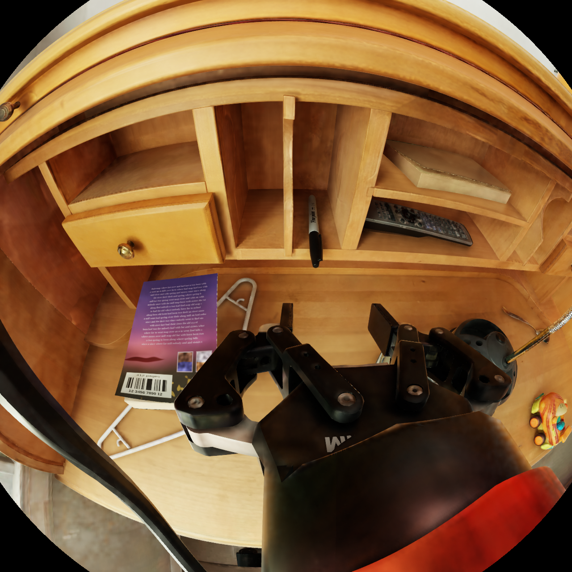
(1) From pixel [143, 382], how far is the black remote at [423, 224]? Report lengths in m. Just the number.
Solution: 0.379
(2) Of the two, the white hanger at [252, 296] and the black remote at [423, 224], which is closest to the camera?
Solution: black remote
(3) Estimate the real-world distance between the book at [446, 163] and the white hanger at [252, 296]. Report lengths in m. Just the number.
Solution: 0.362
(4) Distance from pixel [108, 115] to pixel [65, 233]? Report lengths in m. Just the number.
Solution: 0.276
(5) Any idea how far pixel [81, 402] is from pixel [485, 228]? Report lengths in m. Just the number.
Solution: 0.755
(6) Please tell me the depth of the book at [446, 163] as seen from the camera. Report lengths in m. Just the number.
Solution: 0.227
